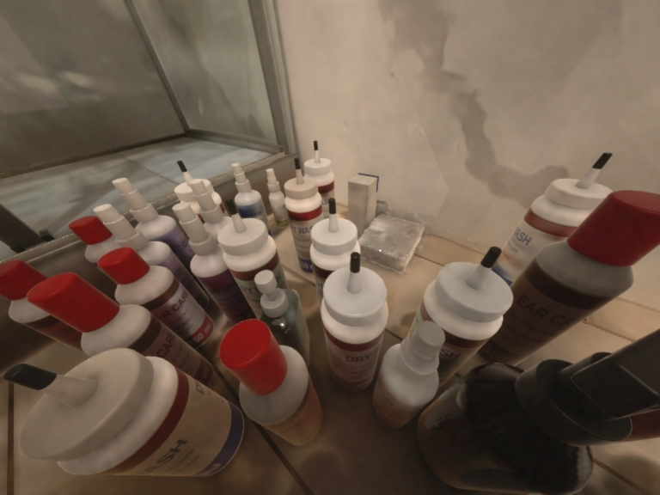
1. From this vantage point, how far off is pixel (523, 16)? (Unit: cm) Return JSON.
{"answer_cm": 21.8}
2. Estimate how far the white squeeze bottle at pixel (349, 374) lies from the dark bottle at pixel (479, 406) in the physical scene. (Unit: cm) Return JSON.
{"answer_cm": 10.3}
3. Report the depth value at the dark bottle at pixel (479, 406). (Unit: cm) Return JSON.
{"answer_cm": 10.2}
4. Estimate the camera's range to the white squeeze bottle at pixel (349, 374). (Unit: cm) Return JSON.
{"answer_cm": 18.0}
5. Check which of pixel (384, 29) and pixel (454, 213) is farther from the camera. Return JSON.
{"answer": "pixel (454, 213)"}
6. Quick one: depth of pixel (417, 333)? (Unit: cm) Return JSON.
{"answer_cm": 10.7}
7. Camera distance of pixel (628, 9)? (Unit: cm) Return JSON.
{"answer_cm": 18.4}
